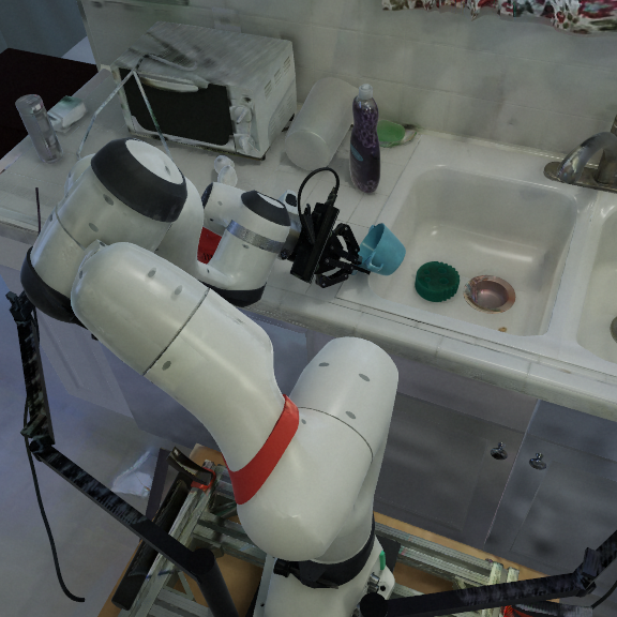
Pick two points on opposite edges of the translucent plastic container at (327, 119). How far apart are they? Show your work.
Physical size ≈ 23.1 cm
Edges: (296, 165), (345, 81)
Size in the image = √((345 − 296)² + (165 − 81)²) = 97 px
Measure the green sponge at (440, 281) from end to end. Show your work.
Physical size ≈ 10.2 cm
Edges: (414, 281), (460, 281)
Size in the image = 460 − 414 = 46 px
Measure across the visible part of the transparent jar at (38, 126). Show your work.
Physical size ≈ 16.5 cm
Edges: (25, 95), (55, 162)
Size in the image = √((55 − 25)² + (162 − 95)²) = 73 px
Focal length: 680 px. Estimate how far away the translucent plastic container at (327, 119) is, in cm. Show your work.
Distance = focal length × physical size ÷ size in the image = 680 × 23.1 ÷ 97 = 161.9 cm
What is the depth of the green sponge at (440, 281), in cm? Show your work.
Distance = focal length × physical size ÷ size in the image = 680 × 10.2 ÷ 46 = 150.8 cm
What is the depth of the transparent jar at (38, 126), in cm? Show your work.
Distance = focal length × physical size ÷ size in the image = 680 × 16.5 ÷ 73 = 153.7 cm
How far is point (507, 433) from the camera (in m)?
1.343
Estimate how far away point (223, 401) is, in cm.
64.4
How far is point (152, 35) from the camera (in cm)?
162.7
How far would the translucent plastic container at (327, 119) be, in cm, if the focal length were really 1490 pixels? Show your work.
Distance = focal length × physical size ÷ size in the image = 1490 × 23.1 ÷ 97 = 354.8 cm
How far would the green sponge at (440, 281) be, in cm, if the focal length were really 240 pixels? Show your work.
Distance = focal length × physical size ÷ size in the image = 240 × 10.2 ÷ 46 = 53.2 cm
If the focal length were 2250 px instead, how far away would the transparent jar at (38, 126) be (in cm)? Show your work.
Distance = focal length × physical size ÷ size in the image = 2250 × 16.5 ÷ 73 = 508.6 cm
